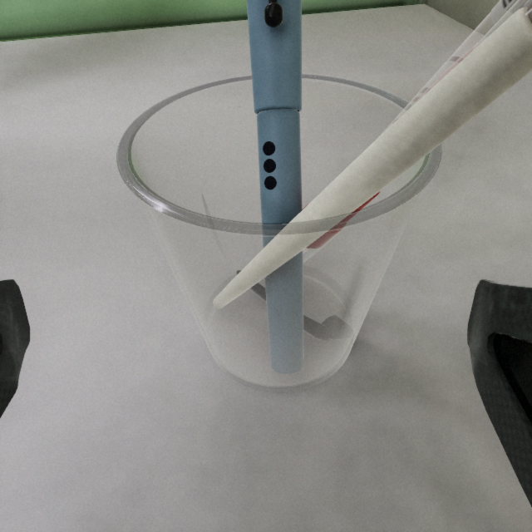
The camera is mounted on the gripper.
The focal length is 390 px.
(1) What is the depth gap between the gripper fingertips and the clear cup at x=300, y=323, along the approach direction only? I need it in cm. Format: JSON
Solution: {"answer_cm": 0.9}
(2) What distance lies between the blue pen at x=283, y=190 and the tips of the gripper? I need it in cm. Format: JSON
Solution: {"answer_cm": 4.2}
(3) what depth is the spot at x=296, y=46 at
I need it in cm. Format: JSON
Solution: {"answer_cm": 10.2}
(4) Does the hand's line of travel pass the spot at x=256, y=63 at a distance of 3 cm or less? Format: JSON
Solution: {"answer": false}
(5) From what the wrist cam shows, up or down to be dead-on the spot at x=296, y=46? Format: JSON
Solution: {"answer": "up"}
